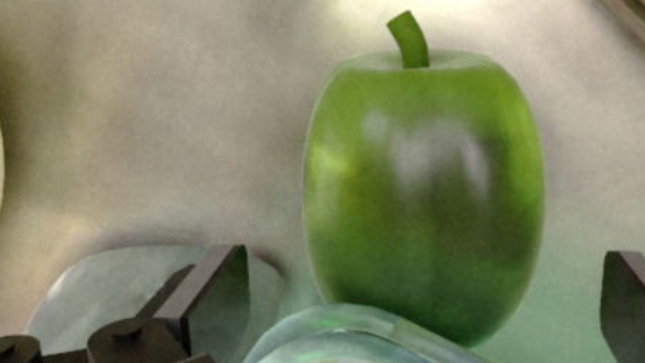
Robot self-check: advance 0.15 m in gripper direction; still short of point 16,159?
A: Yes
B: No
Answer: B
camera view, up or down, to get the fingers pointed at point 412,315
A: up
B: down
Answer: B
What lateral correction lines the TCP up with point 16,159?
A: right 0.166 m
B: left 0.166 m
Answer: B
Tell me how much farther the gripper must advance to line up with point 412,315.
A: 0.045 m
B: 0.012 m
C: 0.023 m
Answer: C
